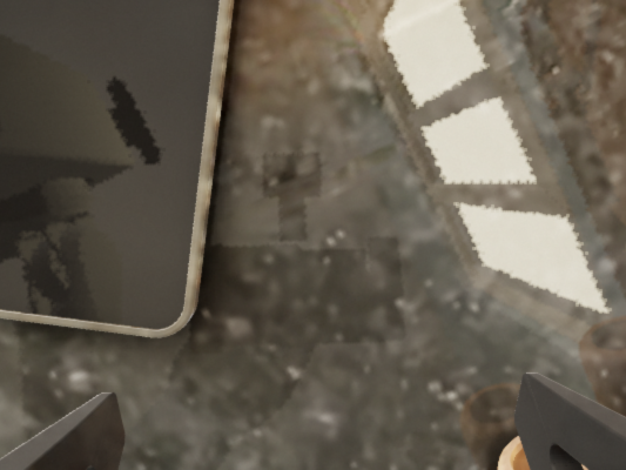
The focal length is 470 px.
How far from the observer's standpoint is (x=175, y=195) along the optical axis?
0.152 meters

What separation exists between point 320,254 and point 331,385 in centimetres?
4.9

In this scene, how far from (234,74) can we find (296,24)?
1.06 inches

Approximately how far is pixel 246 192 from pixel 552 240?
112 mm

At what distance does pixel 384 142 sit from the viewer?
0.164 m

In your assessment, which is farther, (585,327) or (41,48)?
(585,327)

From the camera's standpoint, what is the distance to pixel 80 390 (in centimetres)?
16.9

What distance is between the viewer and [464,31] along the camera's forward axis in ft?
0.531

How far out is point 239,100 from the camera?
6.32 inches

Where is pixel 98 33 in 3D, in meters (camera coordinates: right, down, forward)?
(-0.067, -0.062, 0.146)

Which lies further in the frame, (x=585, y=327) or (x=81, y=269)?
(x=585, y=327)

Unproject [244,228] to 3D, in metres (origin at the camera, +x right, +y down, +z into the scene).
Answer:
(-0.024, -0.002, 0.165)

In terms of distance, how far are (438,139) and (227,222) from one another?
0.262ft

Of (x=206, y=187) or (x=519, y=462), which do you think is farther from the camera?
(x=519, y=462)

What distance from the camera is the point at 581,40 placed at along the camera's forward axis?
16.4cm

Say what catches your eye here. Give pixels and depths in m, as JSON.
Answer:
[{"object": "black phone", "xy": [130, 189], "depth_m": 0.152}]

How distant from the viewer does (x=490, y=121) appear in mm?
166

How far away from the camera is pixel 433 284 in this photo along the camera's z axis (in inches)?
6.73
